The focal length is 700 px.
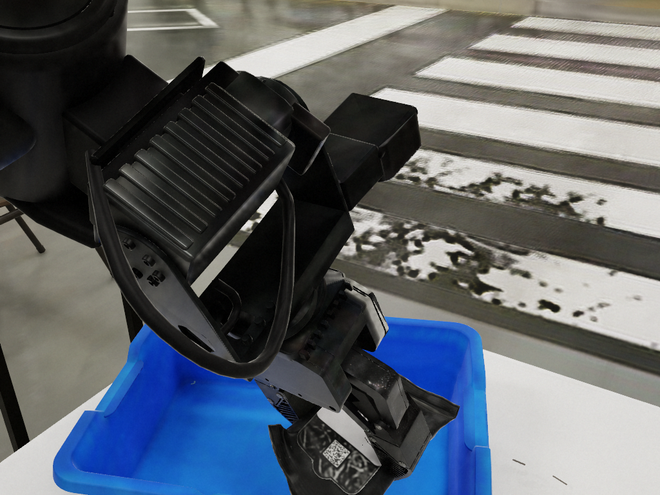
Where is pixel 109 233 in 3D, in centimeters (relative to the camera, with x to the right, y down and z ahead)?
(-7.7, -0.5, 24.3)

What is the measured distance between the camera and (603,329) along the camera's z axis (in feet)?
6.79

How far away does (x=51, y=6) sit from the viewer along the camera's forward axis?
239 millimetres

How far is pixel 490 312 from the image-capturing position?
215.8cm

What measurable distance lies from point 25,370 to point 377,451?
1.79m

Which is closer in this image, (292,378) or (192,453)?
(292,378)

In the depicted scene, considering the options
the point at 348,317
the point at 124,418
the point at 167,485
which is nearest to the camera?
the point at 348,317

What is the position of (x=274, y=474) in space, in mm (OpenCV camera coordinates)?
(-48, 194, 598)

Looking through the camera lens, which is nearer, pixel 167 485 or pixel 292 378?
pixel 292 378

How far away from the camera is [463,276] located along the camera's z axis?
2.36m

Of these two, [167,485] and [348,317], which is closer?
[348,317]

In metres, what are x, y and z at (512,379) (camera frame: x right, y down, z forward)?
(0.184, 0.134, 0.705)

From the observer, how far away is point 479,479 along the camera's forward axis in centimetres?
48.6

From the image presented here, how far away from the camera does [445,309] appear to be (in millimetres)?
2182

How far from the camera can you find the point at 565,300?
2.21 meters

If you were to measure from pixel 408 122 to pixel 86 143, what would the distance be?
0.563 feet

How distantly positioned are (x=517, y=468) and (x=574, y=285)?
180.7 centimetres

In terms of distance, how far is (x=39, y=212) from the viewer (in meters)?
0.33

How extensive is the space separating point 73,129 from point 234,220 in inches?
2.82

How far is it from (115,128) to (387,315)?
192.4 centimetres

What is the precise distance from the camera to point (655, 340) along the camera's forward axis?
2.02 m

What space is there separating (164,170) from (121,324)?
1989 mm

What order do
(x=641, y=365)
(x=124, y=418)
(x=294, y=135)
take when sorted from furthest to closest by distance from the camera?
(x=641, y=365) → (x=124, y=418) → (x=294, y=135)
